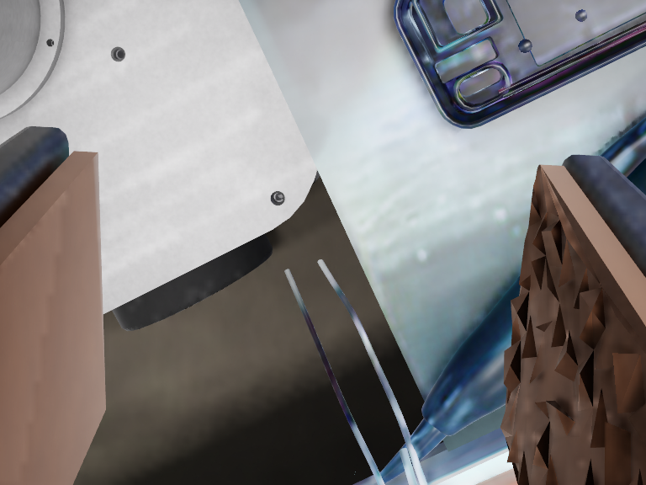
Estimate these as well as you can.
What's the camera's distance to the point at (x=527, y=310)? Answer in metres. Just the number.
0.084

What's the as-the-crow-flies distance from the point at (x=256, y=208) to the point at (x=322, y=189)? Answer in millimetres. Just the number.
382

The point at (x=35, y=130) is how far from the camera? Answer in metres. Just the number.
0.081

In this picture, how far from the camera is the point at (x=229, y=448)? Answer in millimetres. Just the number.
1320

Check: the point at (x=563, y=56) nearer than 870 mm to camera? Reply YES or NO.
YES

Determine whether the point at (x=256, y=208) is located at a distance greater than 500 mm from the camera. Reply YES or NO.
YES

